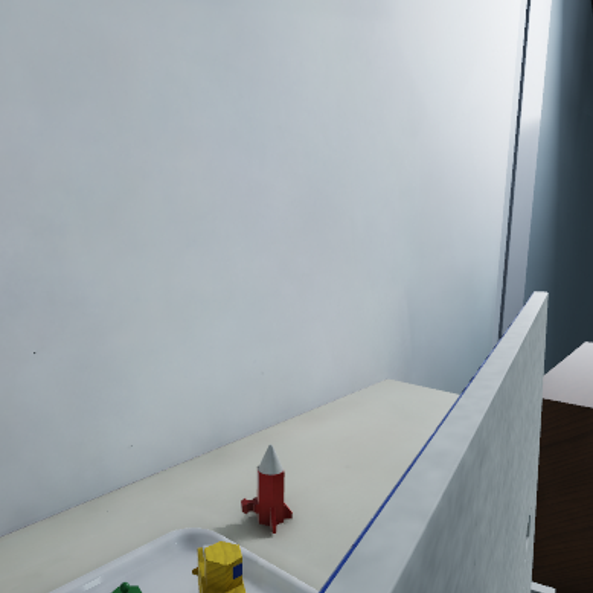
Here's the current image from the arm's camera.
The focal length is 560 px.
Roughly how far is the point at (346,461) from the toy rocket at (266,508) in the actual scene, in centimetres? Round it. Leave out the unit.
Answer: 17
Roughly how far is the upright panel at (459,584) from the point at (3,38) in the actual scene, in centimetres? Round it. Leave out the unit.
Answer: 51
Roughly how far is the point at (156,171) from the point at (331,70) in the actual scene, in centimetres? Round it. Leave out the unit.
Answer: 34
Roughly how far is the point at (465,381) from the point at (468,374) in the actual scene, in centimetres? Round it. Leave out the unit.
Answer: 2
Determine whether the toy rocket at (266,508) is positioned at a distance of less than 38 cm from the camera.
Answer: No.
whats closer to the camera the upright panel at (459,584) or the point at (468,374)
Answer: upright panel at (459,584)
